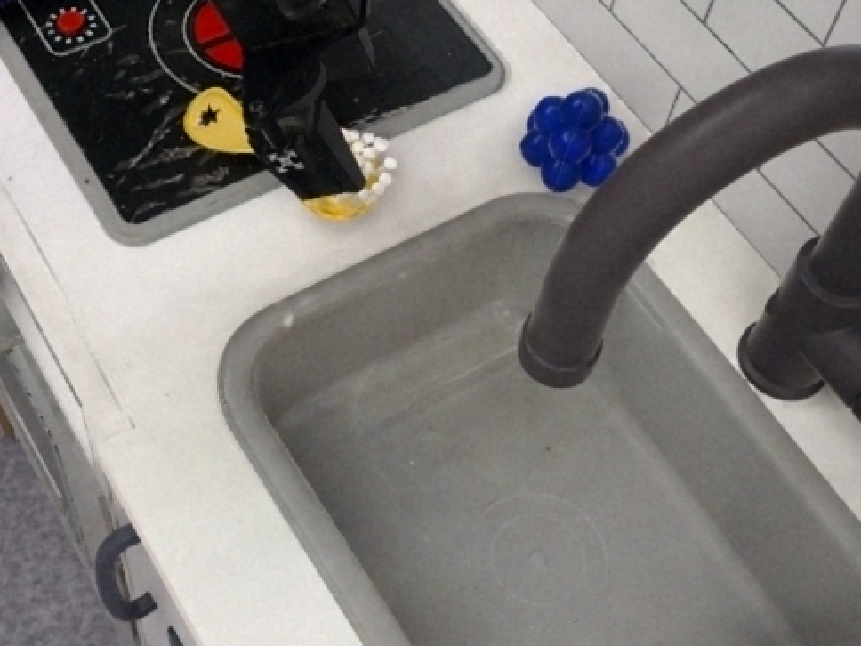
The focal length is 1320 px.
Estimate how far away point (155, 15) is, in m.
0.60
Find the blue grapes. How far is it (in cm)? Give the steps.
Pixel: (571, 148)
Edges: (541, 172), (609, 103)
Size in the image = √((609 − 541)² + (172 − 103)²) = 97 px
Physical size ≈ 4.2 cm
Depth = focal length × physical size / size in the image = 1320 × 4.2 / 97 = 57.2 cm
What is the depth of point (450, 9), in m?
0.62
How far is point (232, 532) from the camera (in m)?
0.47
